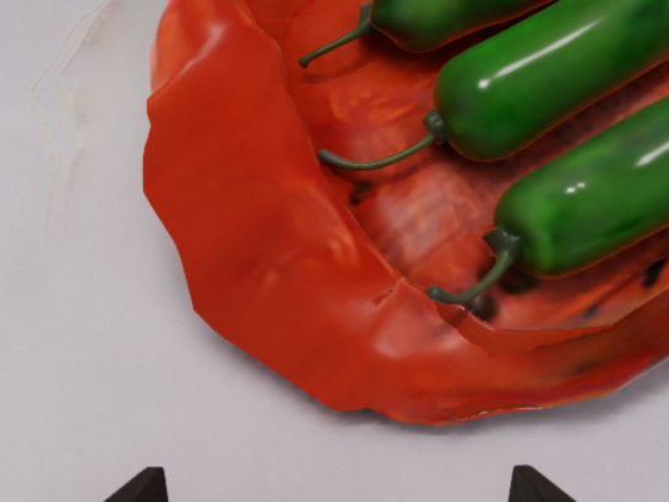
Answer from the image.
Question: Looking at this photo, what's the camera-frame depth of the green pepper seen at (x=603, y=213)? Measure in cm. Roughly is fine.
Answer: 16 cm or so.

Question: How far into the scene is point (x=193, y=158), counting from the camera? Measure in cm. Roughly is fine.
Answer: Approximately 18 cm.

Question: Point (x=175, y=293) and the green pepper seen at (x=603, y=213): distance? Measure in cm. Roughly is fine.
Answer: Roughly 15 cm in a straight line.

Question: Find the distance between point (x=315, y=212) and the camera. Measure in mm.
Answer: Roughly 179 mm from the viewpoint.

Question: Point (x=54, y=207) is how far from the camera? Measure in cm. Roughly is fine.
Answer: That's 24 cm.

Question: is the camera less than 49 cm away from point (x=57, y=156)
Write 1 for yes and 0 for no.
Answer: 1

